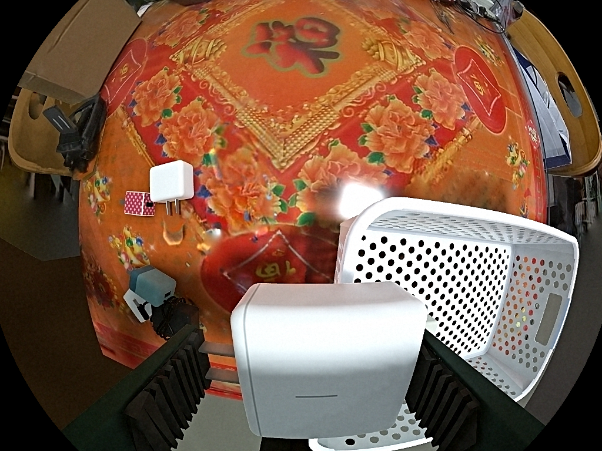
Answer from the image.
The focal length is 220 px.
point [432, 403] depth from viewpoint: 3.7cm.
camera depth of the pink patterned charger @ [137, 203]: 20.2cm.
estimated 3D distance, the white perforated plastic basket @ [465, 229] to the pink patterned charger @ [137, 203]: 34.0cm.
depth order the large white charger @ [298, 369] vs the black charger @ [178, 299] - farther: The black charger.
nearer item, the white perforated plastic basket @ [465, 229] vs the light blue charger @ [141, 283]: The white perforated plastic basket.
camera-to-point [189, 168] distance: 21.3cm.
